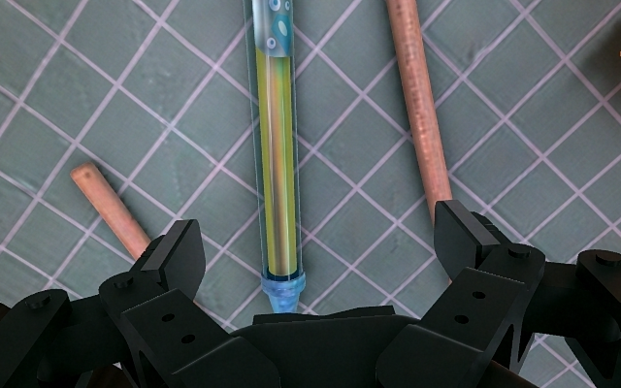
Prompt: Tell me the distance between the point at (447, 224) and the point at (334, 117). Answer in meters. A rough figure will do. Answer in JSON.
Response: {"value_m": 0.14}

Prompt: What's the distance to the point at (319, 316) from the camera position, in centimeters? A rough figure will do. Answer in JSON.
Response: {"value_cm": 9}

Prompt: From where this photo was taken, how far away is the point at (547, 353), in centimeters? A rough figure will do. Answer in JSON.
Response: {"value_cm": 32}

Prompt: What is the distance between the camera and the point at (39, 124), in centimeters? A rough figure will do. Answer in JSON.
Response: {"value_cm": 25}

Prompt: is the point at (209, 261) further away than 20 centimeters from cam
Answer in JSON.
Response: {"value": true}

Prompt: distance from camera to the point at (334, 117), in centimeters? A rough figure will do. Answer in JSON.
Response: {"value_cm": 26}

